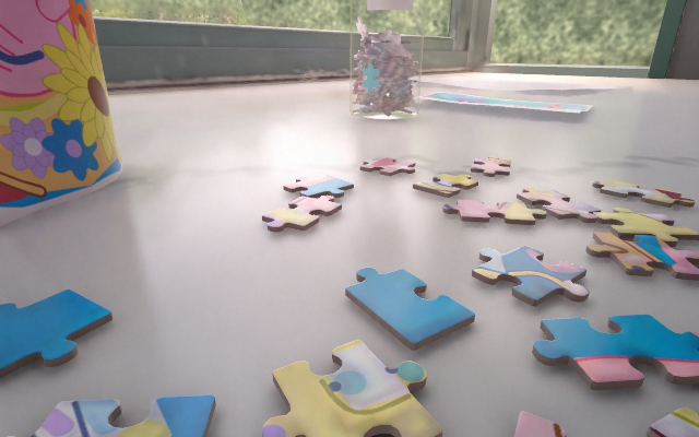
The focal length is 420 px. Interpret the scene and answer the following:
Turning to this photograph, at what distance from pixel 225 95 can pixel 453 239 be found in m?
0.418

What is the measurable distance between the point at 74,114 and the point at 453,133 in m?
0.191

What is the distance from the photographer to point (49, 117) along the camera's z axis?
126 millimetres

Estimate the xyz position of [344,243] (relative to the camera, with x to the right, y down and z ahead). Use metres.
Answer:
(-0.001, 0.006, 0.106)

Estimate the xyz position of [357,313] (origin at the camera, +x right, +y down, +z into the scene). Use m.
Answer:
(0.002, 0.018, 0.077)

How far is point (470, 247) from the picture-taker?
0.104m

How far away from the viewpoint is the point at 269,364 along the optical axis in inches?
2.54

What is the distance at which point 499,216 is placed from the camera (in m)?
0.121

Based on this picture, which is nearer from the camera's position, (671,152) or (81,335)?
(81,335)

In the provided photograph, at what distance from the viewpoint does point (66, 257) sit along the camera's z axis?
98 mm

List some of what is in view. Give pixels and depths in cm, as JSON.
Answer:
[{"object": "colourful picture card", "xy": [521, 104], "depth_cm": 38.4}, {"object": "clear jar", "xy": [384, 47], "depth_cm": 27.8}]

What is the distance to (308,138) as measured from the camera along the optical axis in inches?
9.25

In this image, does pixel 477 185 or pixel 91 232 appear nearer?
pixel 91 232

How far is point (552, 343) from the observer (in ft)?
0.217

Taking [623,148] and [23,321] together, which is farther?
[623,148]

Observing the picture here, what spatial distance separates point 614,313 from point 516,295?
18 mm

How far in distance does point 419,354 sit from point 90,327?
56mm

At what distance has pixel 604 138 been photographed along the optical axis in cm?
23.9
